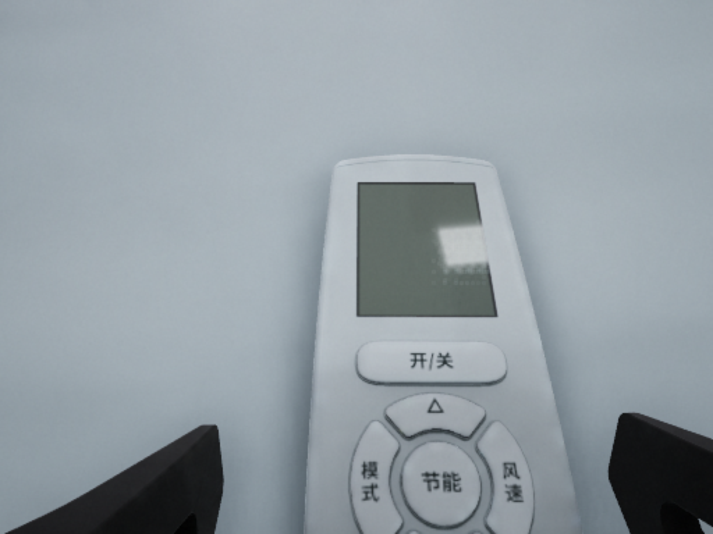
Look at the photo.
(1) From the spot at x=442, y=433, how far is the white remote control at x=396, y=392?
Solution: ~1.2 cm
(2) whats closer to the camera the spot at x=387, y=334 or the spot at x=371, y=168
Solution: Going with the spot at x=387, y=334.
(3) From the camera's viewpoint, is the spot at x=442, y=280 closer in than the spot at x=474, y=459? Return a boolean.
Solution: False
(4) Estimate the camera's range to the spot at x=488, y=406.
Solution: Roughly 10.1 cm from the viewpoint.
